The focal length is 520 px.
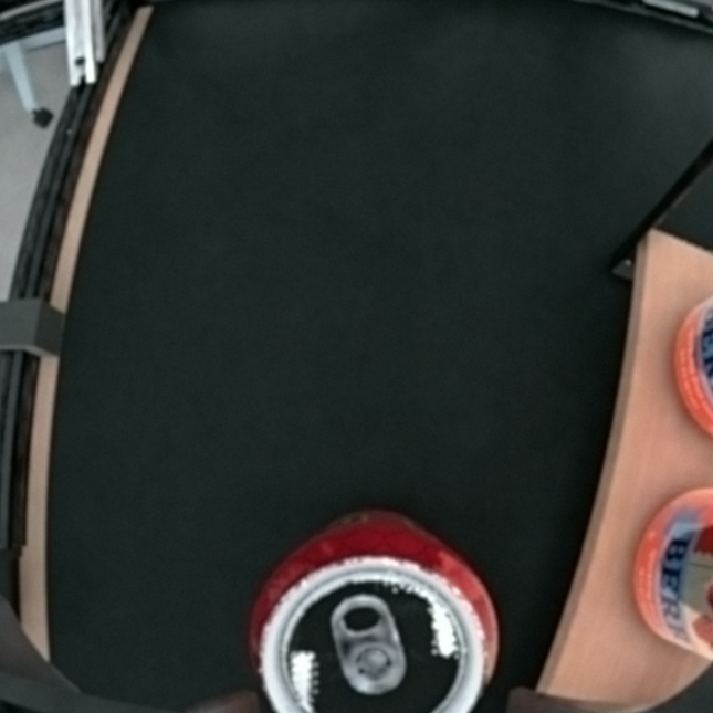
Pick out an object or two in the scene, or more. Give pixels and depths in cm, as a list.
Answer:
- red cola can [365,601]: 11.3 cm

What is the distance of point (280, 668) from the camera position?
0.11 metres

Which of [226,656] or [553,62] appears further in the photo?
[553,62]

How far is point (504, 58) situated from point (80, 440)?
34.6cm

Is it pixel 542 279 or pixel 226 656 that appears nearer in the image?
pixel 226 656

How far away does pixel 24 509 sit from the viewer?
23.7 cm

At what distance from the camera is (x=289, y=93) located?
29.5 centimetres

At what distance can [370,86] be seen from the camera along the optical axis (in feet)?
0.97

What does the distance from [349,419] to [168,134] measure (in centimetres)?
20.8

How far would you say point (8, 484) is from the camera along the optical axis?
22.5 centimetres

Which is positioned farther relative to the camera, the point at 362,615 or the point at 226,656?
the point at 226,656

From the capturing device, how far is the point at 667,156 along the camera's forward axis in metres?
0.28

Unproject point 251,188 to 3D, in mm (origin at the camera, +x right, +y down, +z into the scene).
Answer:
(-58, -94, 278)

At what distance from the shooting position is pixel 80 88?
0.29 metres

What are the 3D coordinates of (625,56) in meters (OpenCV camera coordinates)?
(0.193, -0.217, 0.301)

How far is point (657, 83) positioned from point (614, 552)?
0.32 metres

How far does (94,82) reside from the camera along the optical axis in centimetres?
29.0

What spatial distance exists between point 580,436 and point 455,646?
0.16 meters
